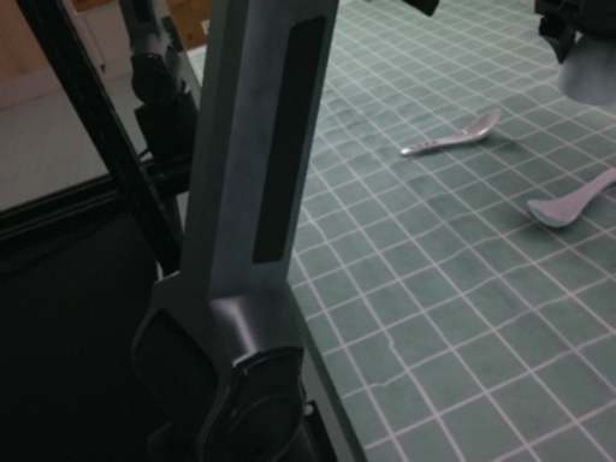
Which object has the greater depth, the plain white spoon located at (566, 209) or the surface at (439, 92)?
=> surface at (439, 92)
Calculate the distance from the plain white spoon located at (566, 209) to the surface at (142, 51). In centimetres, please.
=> 56.2
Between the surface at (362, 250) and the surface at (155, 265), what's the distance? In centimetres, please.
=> 29.1
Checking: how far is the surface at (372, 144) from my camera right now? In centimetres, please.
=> 71.1
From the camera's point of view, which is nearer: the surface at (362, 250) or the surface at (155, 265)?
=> surface at (362, 250)
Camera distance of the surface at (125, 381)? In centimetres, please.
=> 53.5
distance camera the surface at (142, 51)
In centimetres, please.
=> 70.5
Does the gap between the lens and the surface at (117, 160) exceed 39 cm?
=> yes
